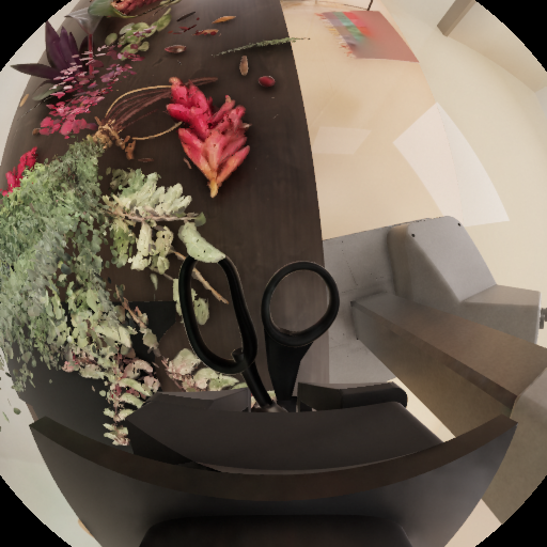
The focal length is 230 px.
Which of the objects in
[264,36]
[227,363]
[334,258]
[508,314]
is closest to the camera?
[227,363]

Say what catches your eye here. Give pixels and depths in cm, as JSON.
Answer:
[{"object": "black handled scissors", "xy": [278, 354], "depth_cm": 11.2}, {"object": "pinkish-red dried flower", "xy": [74, 123], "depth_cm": 12.3}, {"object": "red flower", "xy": [214, 146], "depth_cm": 13.5}, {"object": "green foliage", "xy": [16, 219], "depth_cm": 7.0}]

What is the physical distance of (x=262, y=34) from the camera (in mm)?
152

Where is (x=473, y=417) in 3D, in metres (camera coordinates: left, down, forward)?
(-0.233, 0.167, 0.164)

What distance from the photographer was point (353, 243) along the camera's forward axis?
63.3cm

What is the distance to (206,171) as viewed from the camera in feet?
0.475

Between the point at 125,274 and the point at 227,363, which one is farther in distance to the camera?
the point at 125,274

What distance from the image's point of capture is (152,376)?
17.3 cm

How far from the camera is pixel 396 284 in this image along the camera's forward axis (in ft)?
2.044

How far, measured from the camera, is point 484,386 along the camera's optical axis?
156mm

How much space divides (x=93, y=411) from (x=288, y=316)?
250mm

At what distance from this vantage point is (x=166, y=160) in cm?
16.2

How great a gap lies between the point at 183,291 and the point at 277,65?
0.211m

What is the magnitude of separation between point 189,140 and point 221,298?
4.32 inches

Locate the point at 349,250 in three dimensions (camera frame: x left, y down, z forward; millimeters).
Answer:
(-215, -65, 633)

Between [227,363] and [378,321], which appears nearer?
[227,363]

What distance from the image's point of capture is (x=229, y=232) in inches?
6.56

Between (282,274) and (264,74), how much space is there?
0.609ft
